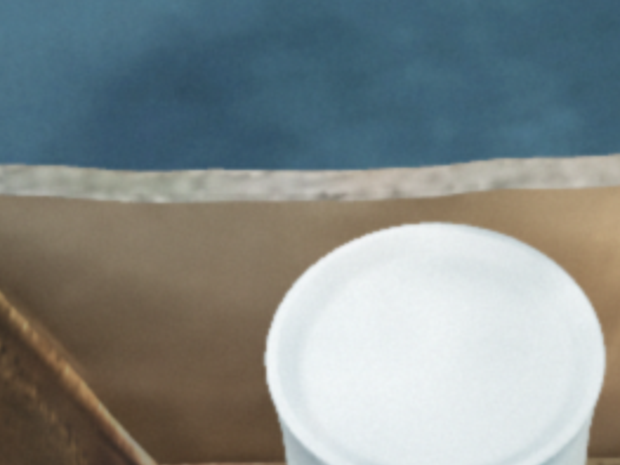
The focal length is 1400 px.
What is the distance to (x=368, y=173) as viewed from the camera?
15.7 cm

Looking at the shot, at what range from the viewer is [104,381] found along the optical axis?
23.3cm

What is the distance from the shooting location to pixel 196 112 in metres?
0.333

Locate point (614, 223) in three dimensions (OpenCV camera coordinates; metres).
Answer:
(0.036, -0.001, 0.163)

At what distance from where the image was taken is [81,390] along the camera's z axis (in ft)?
0.762

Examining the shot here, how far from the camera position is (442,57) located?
33.2 cm

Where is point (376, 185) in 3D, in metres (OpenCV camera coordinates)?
(0.007, -0.005, 0.157)

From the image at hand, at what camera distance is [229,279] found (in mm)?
184

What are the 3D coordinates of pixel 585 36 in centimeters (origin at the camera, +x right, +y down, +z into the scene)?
(6.6, -4.7, 33.1)

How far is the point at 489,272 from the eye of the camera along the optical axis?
0.149 metres

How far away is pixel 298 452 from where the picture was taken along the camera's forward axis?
0.453ft

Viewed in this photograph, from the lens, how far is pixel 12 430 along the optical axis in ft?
0.659
